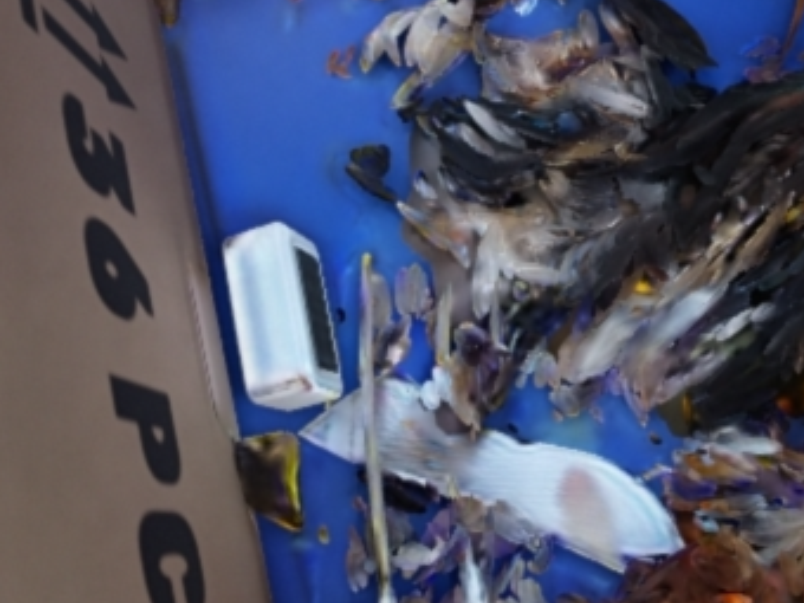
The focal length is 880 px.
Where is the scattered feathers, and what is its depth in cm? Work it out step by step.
Position in the image: (474, 171)
Edges: (474, 442), (540, 38)
Size in pixels = √((540 - 474)² + (442 - 38)²) = 409 px
Actual size ≈ 23.4 cm
Distance = focal length × actual size / size in pixels = 880 × 23.4 / 409 = 50.3 cm
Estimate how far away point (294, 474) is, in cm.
45.6
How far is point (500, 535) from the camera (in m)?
0.448
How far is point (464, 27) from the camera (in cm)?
48.6
